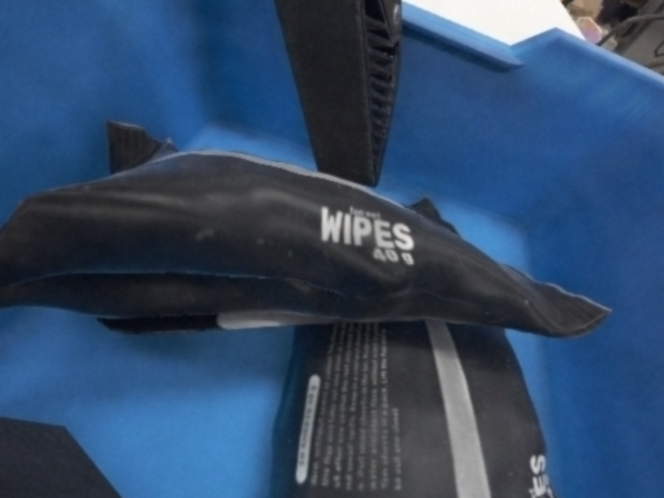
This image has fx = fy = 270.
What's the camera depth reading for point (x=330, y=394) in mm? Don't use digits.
Seventy millimetres
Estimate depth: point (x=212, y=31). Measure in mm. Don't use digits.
One hundred twenty-three millimetres
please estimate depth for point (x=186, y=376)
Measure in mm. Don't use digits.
Ninety-three millimetres
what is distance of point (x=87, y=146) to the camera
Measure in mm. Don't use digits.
One hundred millimetres
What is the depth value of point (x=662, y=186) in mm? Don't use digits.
Ninety-three millimetres
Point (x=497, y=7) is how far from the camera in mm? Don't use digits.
Three hundred sixty-two millimetres
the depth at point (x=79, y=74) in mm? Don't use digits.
Ninety-four millimetres
